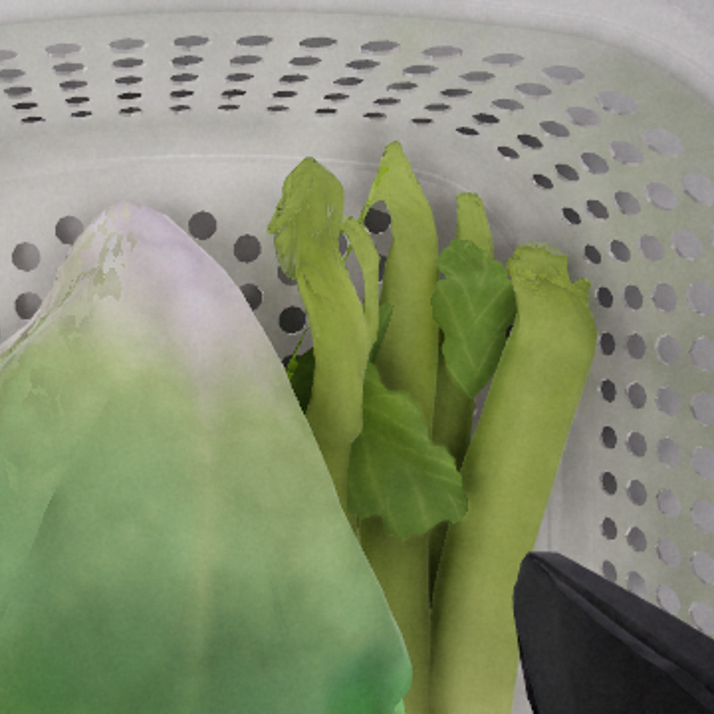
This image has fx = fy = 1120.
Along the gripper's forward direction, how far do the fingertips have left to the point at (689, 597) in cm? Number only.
5.4

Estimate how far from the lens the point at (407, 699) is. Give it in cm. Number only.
26.7

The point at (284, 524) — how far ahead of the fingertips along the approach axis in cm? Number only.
4.8

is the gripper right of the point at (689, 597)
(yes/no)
no

